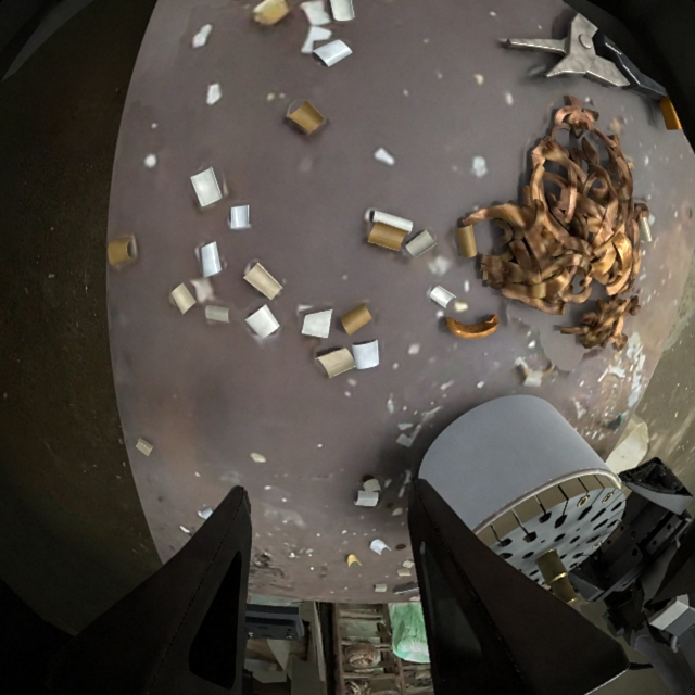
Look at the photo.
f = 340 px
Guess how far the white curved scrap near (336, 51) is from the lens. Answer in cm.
13.0 cm
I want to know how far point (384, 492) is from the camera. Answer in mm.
252 mm
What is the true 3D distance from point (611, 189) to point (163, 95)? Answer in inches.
10.6 in
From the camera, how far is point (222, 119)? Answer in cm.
14.5 cm
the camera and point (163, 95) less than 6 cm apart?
no
